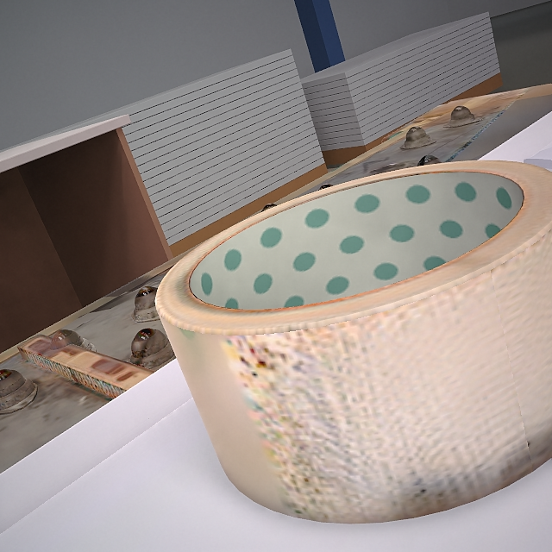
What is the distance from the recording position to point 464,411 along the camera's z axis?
112 mm

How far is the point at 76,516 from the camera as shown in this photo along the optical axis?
154 millimetres

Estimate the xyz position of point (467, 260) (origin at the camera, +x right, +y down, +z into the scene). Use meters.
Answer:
(0.033, -0.003, 0.111)

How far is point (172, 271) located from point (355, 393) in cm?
6.7

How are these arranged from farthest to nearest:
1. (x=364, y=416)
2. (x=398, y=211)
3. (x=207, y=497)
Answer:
(x=398, y=211)
(x=207, y=497)
(x=364, y=416)

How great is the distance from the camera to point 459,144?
24.04 inches

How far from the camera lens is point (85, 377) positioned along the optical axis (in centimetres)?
35.5

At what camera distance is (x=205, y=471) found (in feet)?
0.506

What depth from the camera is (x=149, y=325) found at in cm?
42.3

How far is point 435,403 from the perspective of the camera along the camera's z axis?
0.111 m

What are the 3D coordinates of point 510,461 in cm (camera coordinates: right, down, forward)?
(4.3, 3.4, 11.8)

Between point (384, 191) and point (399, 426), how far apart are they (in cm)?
8.6

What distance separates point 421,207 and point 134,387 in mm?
124

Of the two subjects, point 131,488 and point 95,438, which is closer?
point 131,488

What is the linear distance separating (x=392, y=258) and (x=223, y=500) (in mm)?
86

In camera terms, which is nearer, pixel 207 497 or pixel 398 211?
pixel 207 497

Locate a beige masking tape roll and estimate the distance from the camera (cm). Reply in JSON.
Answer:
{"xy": [411, 404], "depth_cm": 11.1}

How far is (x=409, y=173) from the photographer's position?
6.99 inches
